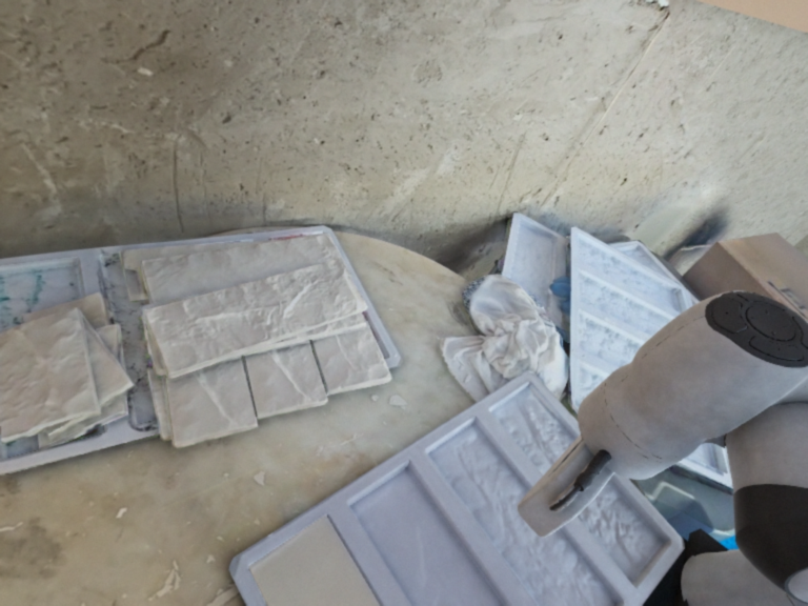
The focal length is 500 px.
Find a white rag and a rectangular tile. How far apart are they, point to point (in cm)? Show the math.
White rag: at (482, 361), depth ≈ 85.4 cm
Rectangular tile: at (217, 325), depth ≈ 67.5 cm
Offset across the image ≈ 39.6 cm
Depth offset = 85.4 − 67.5 = 17.9 cm
Total distance = √(offset across the image² + depth offset²) = √(39.6² + 17.9²) = 43.5 cm
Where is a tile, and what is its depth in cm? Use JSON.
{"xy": [199, 401], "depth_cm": 63.8}
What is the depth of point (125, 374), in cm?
62.4
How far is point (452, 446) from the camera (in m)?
0.730
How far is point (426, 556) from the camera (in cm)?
62.4
